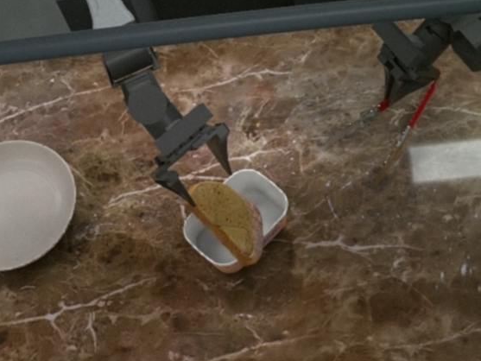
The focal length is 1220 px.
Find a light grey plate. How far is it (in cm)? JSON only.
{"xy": [19, 202], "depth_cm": 212.8}
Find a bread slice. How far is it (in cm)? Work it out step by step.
Location: (211, 207)
Edges: (197, 184), (262, 248)
Size in the image = sqrt((262 - 197)**2 + (248 - 184)**2) = 91 px
Physical size ~ 15.1 cm
Distance = focal length * physical size / size in the image = 1220 * 15.1 / 91 = 202.4 cm
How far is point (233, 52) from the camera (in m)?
2.179
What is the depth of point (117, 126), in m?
2.162
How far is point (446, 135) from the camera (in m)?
2.006
